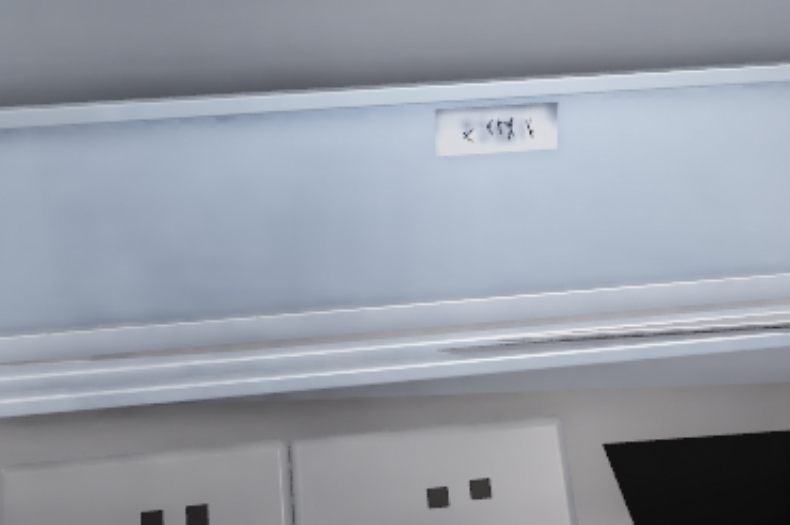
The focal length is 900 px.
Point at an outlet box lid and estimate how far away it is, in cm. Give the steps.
Location: (667, 146)
Edges: (358, 85), (376, 383)
Apparent size = sqrt((376 - 358)^2 + (383 - 85)^2) = 299 px
Real size: about 8.8 cm
Depth = focal length * real size / apparent size = 900 * 8.8 / 299 = 26.5 cm
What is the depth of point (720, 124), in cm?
26.8
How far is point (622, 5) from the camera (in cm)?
25.5
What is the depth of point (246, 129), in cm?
25.2
